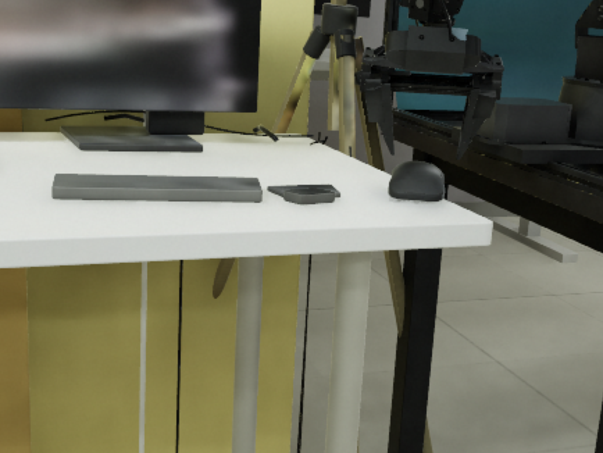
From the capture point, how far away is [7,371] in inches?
58.09

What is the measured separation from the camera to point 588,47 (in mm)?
1265

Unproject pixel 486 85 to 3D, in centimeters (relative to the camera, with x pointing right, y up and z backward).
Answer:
(19.7, 14.9, -100.2)

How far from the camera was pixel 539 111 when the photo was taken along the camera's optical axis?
119.5 centimetres

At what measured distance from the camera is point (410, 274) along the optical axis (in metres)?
1.641

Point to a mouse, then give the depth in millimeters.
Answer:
[418, 174], 1074 millimeters

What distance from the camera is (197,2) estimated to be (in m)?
1.313

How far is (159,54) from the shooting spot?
4.308ft

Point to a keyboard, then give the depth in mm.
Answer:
(154,189), 991 mm

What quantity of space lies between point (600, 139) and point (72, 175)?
0.665 metres

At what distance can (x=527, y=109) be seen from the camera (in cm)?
118.9

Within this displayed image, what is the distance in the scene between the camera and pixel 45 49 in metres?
1.267

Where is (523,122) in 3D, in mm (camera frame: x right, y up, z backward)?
(280, 130, -1192)

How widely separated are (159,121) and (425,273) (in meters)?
0.547
